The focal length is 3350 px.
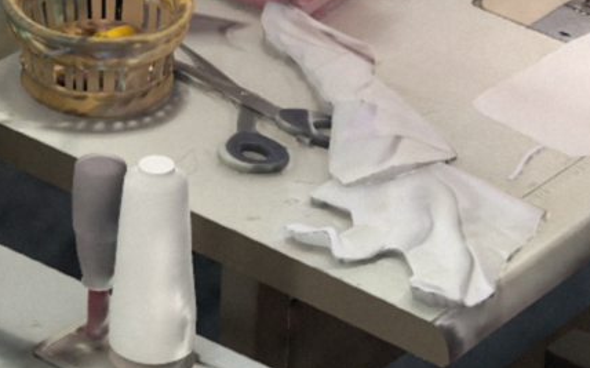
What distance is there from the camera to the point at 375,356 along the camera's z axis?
3.02 metres

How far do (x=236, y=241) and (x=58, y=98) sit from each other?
0.23m

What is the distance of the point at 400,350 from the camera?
3058mm

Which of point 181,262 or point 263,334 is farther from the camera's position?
point 263,334

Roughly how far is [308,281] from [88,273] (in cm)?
19.1

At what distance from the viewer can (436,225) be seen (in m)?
2.61

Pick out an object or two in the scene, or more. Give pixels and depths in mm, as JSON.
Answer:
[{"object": "scissors", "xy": [302, 117], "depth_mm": 2753}, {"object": "white thread cone", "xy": [142, 287], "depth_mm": 2441}, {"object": "white cloth", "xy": [371, 121], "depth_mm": 2719}, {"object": "wicker basket", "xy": [137, 59], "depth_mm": 2718}, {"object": "grey sewing machine slide plate", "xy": [574, 26], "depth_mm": 2928}]

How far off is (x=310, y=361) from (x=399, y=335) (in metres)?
0.40

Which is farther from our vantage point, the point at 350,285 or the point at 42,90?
the point at 42,90

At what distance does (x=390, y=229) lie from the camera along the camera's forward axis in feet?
8.54

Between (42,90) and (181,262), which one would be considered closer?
(181,262)

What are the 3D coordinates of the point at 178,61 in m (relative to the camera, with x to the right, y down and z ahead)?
(-0.098, -0.104, 2.833)

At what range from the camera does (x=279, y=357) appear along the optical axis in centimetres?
282.7

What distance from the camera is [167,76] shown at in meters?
2.77

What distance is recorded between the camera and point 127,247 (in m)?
2.44

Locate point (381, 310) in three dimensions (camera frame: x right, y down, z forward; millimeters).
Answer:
(66, 96, 2548)

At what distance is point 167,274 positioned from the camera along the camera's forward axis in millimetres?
2438

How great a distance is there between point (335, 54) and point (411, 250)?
31.4 cm
